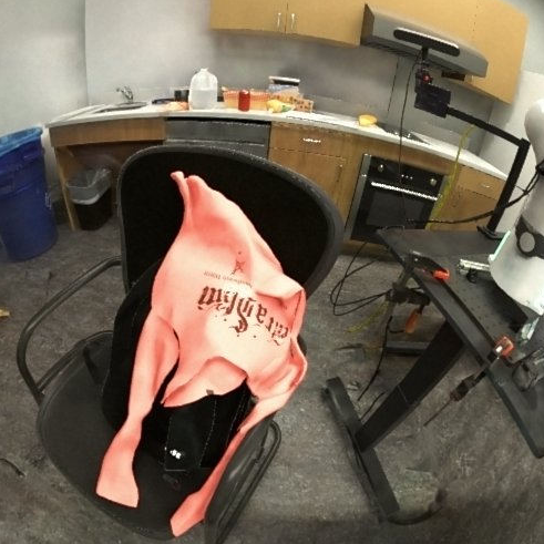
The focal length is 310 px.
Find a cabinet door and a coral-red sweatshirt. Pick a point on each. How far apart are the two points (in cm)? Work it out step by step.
Cabinet door: at (305, 11), depth ≈ 119.6 cm
Coral-red sweatshirt: at (233, 276), depth ≈ 50.5 cm
Offset across the image ≈ 164.3 cm
Depth offset = 119.6 − 50.5 = 69.1 cm
Straight-line distance = √(offset across the image² + depth offset²) = √(164.3² + 69.1²) = 178.2 cm
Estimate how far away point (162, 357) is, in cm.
52.7
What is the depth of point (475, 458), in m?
0.99
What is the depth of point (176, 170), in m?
0.61
